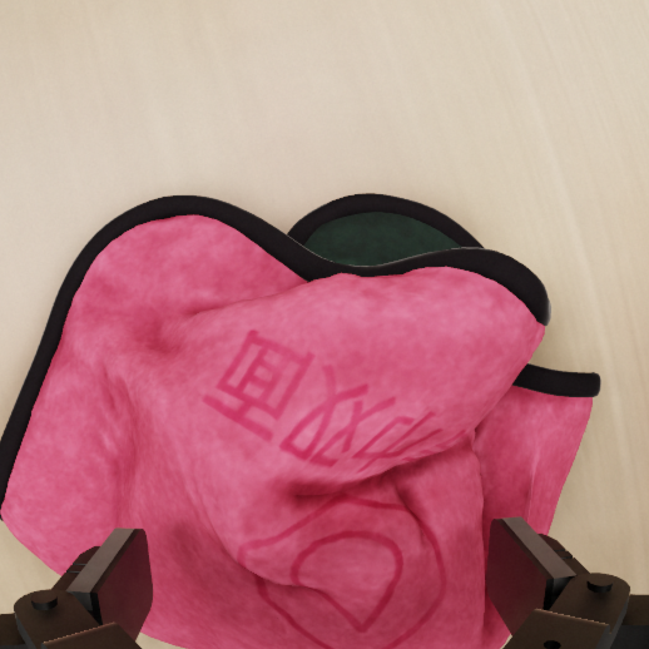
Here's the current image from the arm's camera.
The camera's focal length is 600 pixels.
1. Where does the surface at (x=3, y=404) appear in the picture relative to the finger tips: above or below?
Above
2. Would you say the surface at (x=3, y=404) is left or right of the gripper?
Left
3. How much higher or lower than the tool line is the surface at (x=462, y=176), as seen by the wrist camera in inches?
Up 4.3 inches
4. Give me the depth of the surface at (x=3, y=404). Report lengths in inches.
8.2 inches
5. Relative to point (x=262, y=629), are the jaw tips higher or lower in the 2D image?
Higher
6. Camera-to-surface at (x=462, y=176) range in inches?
8.1 inches
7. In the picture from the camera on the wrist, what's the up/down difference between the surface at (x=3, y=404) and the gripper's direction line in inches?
Up 1.0 inches
